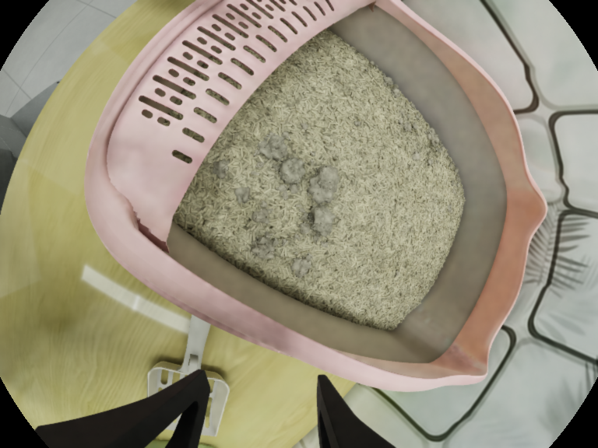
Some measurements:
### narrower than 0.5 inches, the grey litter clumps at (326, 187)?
no

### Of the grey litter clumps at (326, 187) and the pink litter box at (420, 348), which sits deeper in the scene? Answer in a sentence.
I'd go with the pink litter box.

